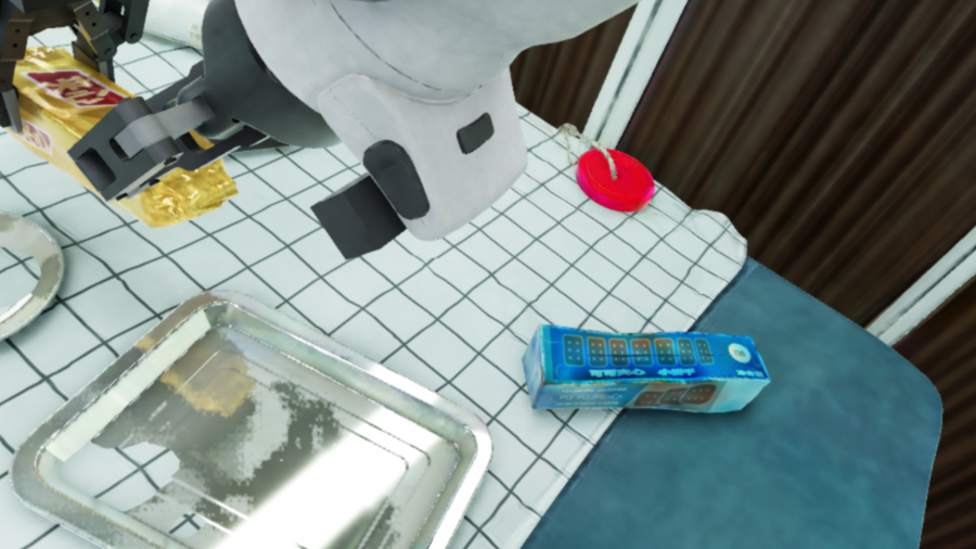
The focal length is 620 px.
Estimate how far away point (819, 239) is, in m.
0.78
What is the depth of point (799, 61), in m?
0.64
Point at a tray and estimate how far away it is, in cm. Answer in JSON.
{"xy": [212, 377], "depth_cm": 43.0}
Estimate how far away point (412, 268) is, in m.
0.55
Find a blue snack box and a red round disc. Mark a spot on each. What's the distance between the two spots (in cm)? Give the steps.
Blue snack box: pixel (582, 361), depth ≈ 48.0 cm
Red round disc: pixel (617, 174), depth ≈ 69.5 cm
Offset in the image plane ≈ 19.2 cm
Depth offset = 69.5 − 48.0 = 21.5 cm
Straight-line distance = √(offset in the image plane² + depth offset²) = √(19.2² + 21.5²) = 28.8 cm
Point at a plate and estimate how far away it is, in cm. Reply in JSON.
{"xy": [23, 314], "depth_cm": 41.3}
